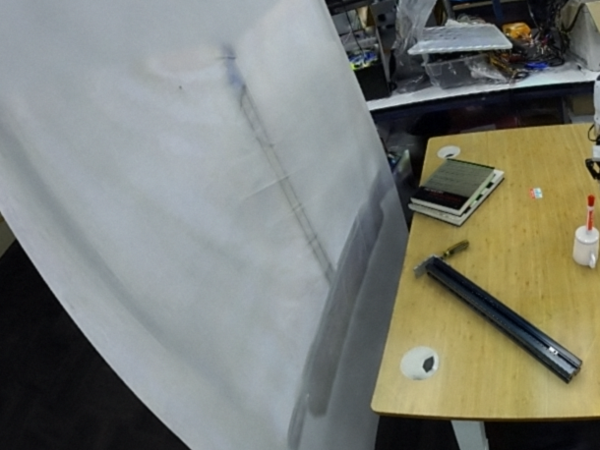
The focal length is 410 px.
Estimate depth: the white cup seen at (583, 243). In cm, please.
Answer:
85.6 cm
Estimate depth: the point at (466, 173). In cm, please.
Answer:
129.1 cm
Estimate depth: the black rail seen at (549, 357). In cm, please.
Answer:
71.9 cm
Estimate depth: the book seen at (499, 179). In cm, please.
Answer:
127.3 cm
